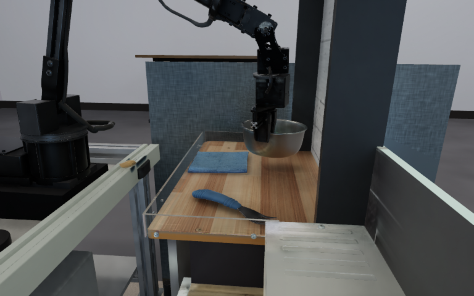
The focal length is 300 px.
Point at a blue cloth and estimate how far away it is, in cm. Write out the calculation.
Pixel: (218, 163)
Endpoints: (192, 162), (247, 162)
Size in pixels = 247 - 192 = 55 px
True size ≈ 10.7 cm
Distance = focal length * true size / size in pixels = 300 * 10.7 / 55 = 58.4 cm
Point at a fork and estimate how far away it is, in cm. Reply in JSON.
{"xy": [224, 200], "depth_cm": 40.9}
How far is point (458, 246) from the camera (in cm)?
17.9
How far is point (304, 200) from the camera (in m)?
0.44
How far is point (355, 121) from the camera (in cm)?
30.4
